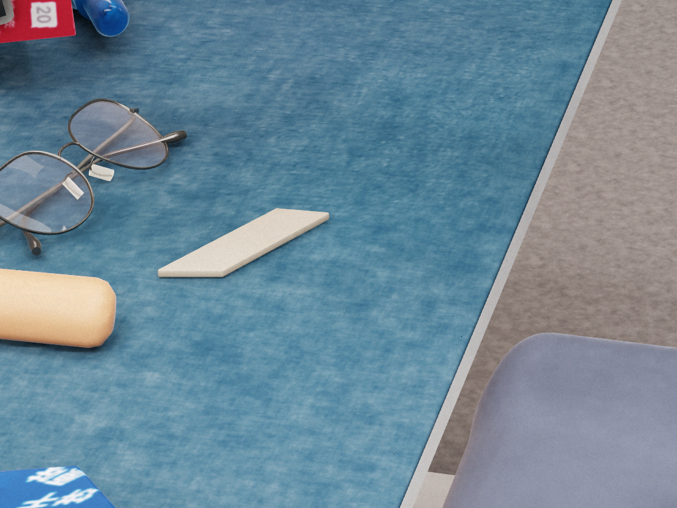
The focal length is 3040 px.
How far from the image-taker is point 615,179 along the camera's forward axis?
3.071 metres

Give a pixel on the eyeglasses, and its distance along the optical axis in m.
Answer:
(54, 187), 1.450 m

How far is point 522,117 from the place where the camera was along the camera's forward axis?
5.079 feet

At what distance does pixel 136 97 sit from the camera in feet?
5.156

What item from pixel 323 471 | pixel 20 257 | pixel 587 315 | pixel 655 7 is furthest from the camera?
pixel 655 7

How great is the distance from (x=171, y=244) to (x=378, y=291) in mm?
107

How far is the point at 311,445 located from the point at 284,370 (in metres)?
0.061

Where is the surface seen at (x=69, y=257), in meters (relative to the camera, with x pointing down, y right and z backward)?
(0.002, -0.126, -1.424)

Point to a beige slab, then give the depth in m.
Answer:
(279, 232), 1.434 m

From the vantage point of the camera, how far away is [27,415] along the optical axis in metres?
1.304

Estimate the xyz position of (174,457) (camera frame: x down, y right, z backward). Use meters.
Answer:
(0.085, -0.069, -1.274)

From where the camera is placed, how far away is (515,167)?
4.922 ft

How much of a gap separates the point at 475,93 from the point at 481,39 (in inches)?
2.56

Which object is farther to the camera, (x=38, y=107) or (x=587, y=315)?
(x=587, y=315)

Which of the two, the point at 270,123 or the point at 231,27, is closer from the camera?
the point at 270,123

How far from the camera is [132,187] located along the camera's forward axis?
1.485 metres

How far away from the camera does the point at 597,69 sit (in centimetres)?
329.4

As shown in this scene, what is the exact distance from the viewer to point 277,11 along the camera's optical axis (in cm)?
166.2

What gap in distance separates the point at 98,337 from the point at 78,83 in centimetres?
27.8
